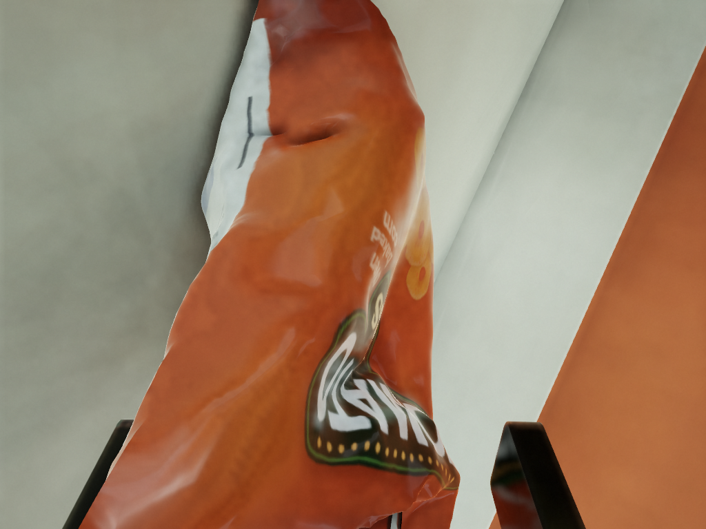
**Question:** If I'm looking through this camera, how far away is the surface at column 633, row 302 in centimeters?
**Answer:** The surface at column 633, row 302 lies at roughly 33.3 centimeters from the camera.

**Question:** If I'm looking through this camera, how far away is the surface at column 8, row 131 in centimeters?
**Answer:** The surface at column 8, row 131 lies at roughly 7.6 centimeters from the camera.

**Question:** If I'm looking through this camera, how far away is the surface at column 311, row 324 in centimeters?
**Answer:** The surface at column 311, row 324 lies at roughly 6.8 centimeters from the camera.

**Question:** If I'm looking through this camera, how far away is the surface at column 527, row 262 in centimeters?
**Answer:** The surface at column 527, row 262 lies at roughly 34.6 centimeters from the camera.

